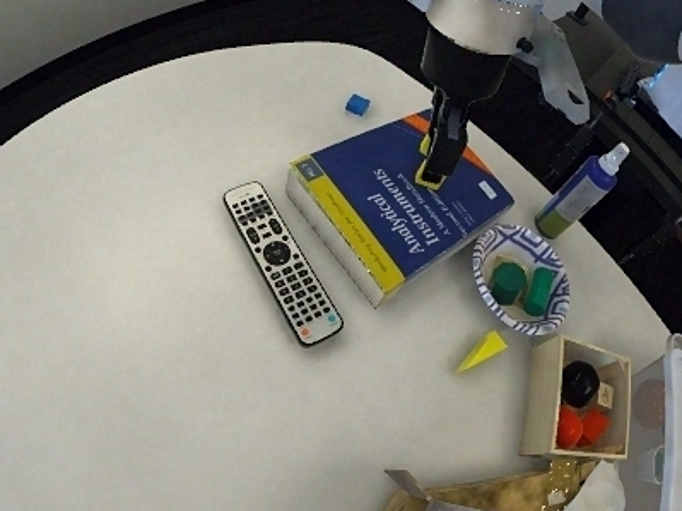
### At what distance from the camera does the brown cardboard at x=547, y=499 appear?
293 mm

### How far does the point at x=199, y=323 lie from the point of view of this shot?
376 mm

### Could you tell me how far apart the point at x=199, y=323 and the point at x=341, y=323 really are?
146 mm

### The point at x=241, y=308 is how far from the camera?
393 mm

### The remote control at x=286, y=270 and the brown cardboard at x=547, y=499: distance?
364 mm

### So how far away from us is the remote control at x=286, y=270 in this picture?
398 mm

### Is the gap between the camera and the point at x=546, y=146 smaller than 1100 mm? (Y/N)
N

